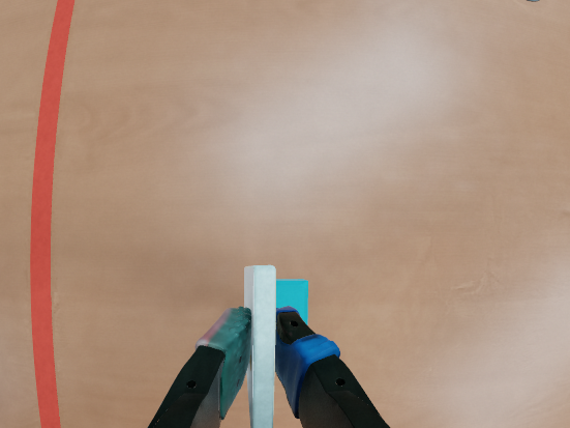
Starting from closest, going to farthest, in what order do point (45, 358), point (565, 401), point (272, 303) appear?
1. point (272, 303)
2. point (45, 358)
3. point (565, 401)

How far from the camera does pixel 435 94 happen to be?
32.4cm

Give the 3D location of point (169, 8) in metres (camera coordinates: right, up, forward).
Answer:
(-0.098, 0.185, 0.317)

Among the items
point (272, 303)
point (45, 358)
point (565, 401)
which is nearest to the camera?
point (272, 303)

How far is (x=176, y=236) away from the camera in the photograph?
29.1 cm

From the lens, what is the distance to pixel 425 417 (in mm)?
287

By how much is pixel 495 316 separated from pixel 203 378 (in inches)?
11.70

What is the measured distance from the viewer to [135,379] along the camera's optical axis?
0.273m

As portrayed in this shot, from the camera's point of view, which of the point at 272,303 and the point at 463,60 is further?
the point at 463,60

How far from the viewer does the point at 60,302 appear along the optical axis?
0.906ft

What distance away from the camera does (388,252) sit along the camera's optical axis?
30.2cm

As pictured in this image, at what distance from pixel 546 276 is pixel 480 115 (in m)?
0.154

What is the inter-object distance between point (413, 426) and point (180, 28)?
38.5cm

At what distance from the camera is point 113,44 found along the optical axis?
30.9cm

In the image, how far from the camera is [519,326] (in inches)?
11.95

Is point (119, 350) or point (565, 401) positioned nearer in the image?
point (119, 350)

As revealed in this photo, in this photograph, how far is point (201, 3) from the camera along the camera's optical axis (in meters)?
0.319

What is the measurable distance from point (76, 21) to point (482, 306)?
1.434 feet

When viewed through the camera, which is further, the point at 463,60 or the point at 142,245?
the point at 463,60

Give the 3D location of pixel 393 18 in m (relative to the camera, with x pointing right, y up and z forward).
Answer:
(0.102, 0.179, 0.332)

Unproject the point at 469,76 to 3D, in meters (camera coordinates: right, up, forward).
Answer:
(0.170, 0.127, 0.330)

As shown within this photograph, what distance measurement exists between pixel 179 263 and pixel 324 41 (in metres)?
0.218

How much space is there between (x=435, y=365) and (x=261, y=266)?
0.838 ft
